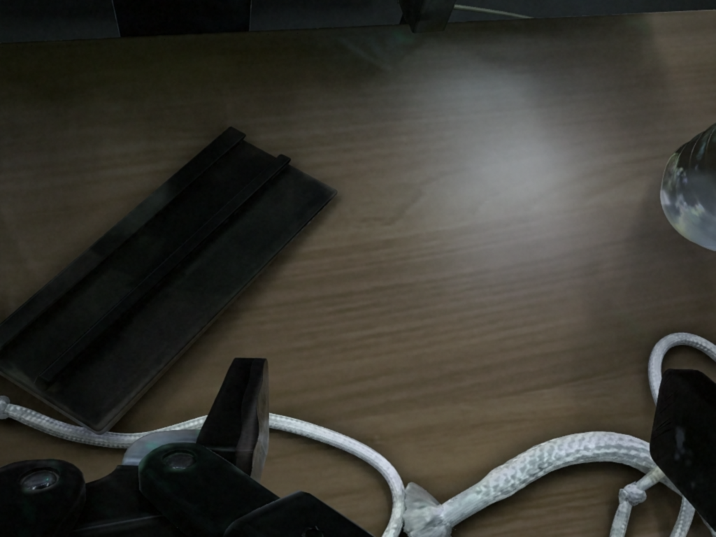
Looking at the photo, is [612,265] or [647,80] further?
[647,80]

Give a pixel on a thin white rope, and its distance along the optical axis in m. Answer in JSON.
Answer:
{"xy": [365, 455], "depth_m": 0.334}

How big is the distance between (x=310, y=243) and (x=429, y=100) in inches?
4.18

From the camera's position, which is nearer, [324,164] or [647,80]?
[324,164]

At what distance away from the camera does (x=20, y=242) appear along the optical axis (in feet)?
1.121

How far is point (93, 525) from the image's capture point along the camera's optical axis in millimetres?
102

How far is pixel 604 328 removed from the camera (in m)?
0.379

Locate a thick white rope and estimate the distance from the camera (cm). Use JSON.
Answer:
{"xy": [629, 449], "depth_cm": 34.8}

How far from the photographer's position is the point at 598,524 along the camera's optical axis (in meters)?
0.349

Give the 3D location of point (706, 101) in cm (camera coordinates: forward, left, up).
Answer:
(43.3, -20.3, 9.7)

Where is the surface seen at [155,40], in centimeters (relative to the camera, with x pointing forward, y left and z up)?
(38.4, 10.5, 11.8)

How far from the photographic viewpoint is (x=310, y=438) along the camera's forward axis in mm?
334

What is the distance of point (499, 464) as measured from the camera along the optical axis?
349 mm

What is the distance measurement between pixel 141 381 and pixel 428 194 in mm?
169

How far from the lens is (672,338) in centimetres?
37.7

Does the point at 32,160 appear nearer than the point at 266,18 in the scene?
Yes

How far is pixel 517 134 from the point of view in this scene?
404mm

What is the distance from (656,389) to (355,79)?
0.221 m

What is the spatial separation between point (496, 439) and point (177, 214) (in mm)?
186
